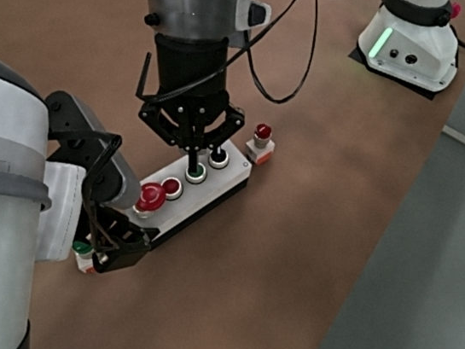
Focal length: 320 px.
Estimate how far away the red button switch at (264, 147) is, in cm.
54.7
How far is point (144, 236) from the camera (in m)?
0.366
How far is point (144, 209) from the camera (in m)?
0.395
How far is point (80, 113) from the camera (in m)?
0.268
